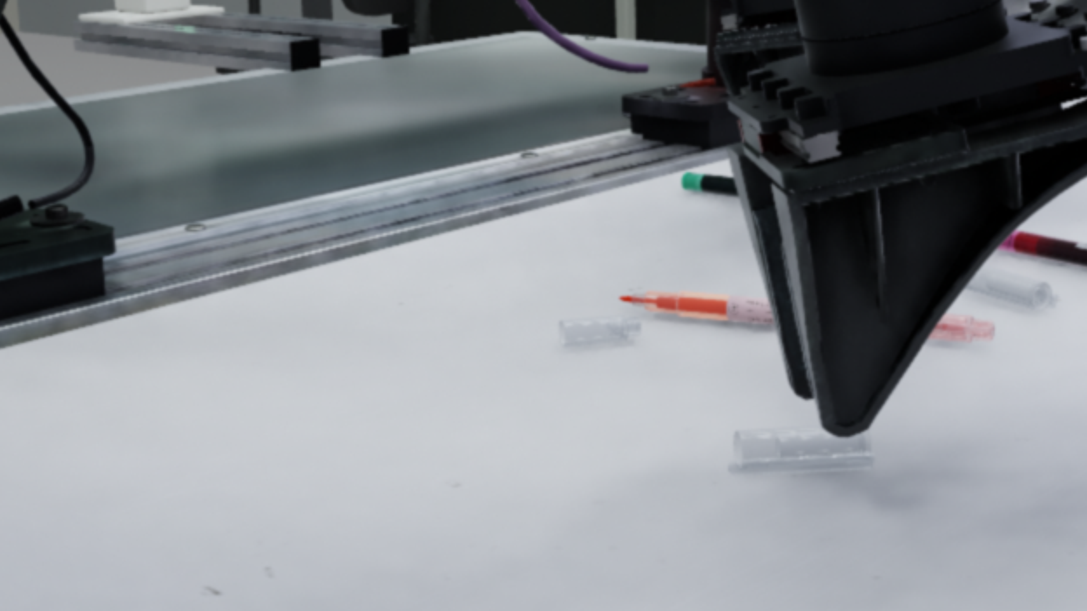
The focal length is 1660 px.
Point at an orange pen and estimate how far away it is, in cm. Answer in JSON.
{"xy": [680, 303], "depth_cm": 66.2}
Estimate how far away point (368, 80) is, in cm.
135.4
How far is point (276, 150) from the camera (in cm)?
105.5
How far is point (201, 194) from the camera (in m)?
0.929
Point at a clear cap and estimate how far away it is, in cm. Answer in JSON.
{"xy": [795, 441], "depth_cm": 50.0}
